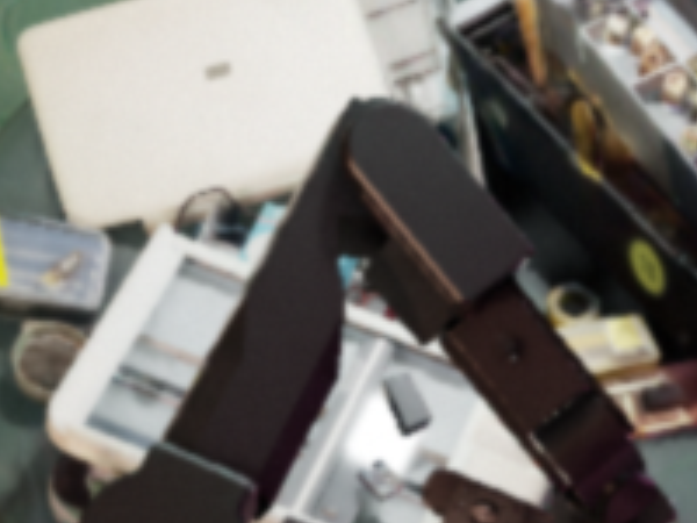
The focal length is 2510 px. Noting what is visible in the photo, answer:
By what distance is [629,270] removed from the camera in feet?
8.238

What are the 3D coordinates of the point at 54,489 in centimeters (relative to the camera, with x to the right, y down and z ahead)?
(-26.7, 20.7, 227.6)

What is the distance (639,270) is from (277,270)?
0.721 meters

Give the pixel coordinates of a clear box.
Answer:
(19, 252)

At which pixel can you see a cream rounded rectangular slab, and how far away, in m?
[200, 116], 2.548 m

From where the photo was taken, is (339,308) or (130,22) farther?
(130,22)

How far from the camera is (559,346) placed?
1.911 metres

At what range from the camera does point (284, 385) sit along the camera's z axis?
71.90 inches

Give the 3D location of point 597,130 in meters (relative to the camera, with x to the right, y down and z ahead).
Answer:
(0.251, -0.132, 2.531)

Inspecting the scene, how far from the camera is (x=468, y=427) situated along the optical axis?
88.54 inches

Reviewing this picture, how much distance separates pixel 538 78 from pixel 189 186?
36.6 cm

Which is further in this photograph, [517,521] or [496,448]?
[496,448]

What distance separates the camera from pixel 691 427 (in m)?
2.443

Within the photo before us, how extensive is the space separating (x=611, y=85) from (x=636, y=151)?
0.229 ft

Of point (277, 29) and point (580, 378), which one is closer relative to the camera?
point (580, 378)

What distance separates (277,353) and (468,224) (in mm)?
183

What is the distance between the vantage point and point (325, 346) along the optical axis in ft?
6.062

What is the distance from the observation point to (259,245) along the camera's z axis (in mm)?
2455

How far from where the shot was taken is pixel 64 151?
2541mm
